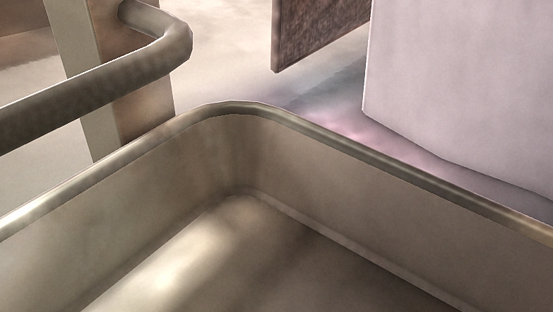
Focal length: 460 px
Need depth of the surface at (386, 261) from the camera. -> 18.6cm
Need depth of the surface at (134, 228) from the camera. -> 18.4cm
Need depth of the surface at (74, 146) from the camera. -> 50.9cm
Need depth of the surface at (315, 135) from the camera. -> 18.9cm
